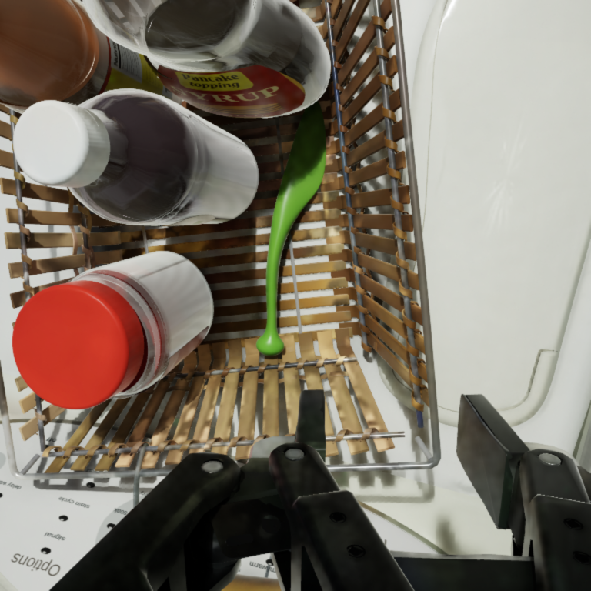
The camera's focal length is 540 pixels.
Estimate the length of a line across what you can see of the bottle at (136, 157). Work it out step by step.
Physical size ≈ 6.2 cm
Edges: (103, 218), (168, 99)
Size in the image = √((168 − 103)² + (218 − 99)²) = 136 px
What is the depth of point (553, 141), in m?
0.330
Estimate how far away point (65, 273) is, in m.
0.407
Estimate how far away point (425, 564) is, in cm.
9.3
